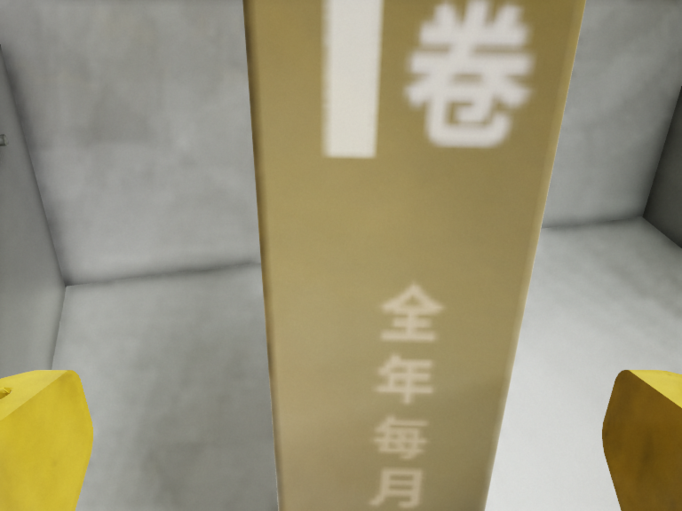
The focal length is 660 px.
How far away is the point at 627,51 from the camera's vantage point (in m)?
0.38

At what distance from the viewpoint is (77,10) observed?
0.977 feet

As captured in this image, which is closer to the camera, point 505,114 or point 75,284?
point 505,114

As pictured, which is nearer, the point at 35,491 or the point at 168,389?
the point at 35,491

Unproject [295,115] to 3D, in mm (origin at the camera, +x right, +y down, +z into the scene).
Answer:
(-5, -16, 78)

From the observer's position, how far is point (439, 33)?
7.2cm

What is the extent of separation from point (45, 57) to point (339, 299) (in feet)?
0.89

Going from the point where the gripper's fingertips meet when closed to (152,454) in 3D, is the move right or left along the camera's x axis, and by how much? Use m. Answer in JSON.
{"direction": "left", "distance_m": 0.079}

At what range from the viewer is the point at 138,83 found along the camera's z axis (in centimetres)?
32.1

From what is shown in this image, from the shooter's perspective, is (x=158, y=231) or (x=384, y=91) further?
(x=158, y=231)

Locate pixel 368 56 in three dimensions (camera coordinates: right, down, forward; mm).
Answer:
(3, -22, 74)

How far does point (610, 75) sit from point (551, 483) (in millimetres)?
239

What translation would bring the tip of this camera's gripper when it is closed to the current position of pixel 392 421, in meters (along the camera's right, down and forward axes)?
(0.007, 0.006, 0.012)

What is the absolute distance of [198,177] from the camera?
1.164ft

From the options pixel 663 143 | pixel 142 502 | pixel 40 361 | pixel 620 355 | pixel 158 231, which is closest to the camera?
pixel 142 502

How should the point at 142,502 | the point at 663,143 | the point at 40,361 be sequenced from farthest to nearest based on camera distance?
the point at 663,143, the point at 40,361, the point at 142,502

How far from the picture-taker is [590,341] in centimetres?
33.6

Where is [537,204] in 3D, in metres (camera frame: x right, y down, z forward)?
(0.025, -0.006, 0.084)

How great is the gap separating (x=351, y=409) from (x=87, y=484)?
197 millimetres

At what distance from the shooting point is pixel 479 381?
100 millimetres

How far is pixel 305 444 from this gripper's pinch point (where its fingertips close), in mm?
20

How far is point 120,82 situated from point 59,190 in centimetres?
6.7

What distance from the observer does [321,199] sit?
84mm

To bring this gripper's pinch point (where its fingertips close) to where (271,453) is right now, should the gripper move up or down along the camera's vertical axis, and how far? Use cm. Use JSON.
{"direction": "down", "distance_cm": 6.2}

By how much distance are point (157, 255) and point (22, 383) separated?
0.30 metres

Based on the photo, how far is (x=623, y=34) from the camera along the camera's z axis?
369 mm
